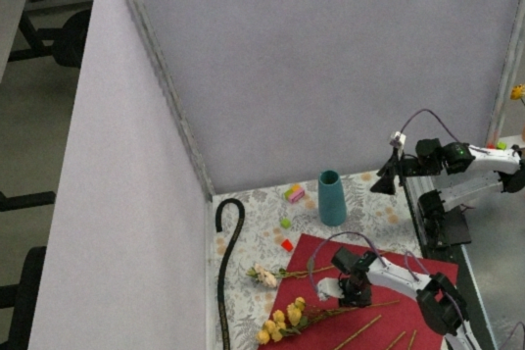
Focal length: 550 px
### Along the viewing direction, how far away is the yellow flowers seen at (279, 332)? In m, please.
1.67

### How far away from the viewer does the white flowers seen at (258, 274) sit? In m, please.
1.78

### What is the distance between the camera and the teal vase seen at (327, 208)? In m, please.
1.85

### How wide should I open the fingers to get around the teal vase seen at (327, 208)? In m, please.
0.09

